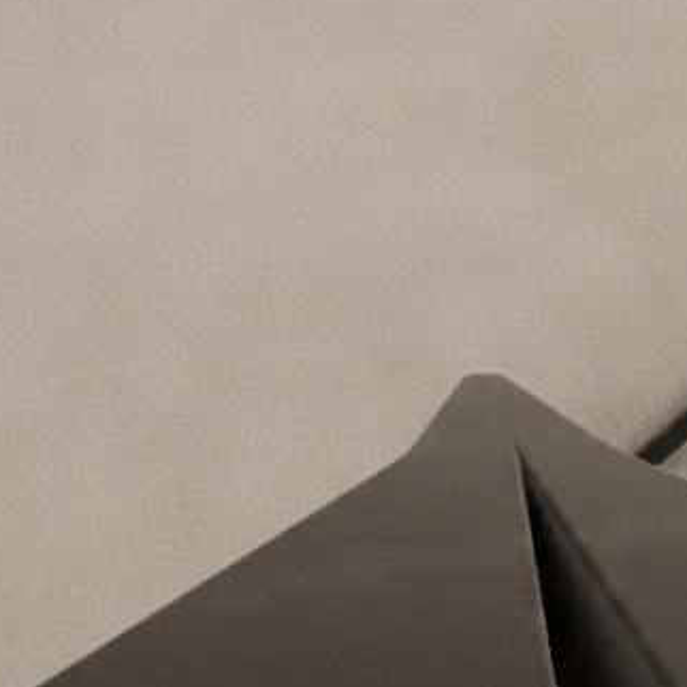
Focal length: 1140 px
range to the spot at (295, 133): 94 centimeters
range to the spot at (489, 11): 94 centimeters
depth of the spot at (393, 387): 92 centimeters
the spot at (263, 86) range from camera: 95 centimeters
measured depth of the spot at (312, 378): 93 centimeters
the spot at (453, 333) depth (from camera): 92 centimeters
camera depth of the spot at (353, 3): 95 centimeters
dist the spot at (312, 378) to the spot at (295, 133): 20 centimeters
